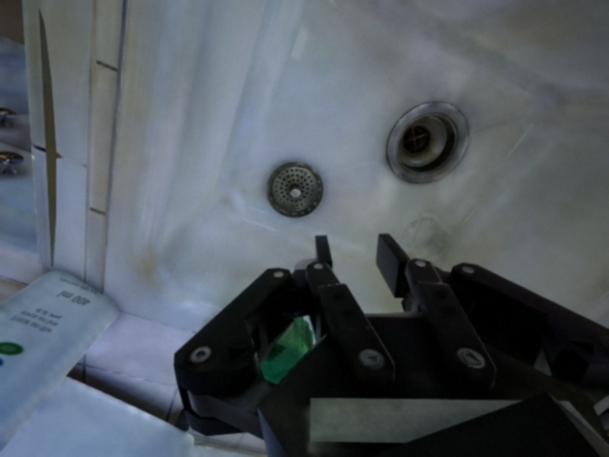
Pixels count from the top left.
Q: From where the camera sits, does the surface at [394, 252] lie nearer than the sink strainer seen at [297, 187]? Reply YES or NO.
A: YES
Q: Next, the distance between the surface at [105, 177] and the sink strainer seen at [297, 187]. (Unit: cm)
A: Approximately 24 cm.
Q: Need the farther of the surface at [5, 97] and the surface at [105, 177] from the camera.
A: It would be the surface at [5, 97].
Q: Give me the range from the camera to the surface at [578, 323]. (Unit: cm)
A: Close to 9 cm.
Q: Of the surface at [253, 49] and the surface at [302, 159], which sits deeper in the scene?
A: The surface at [302, 159] is further.
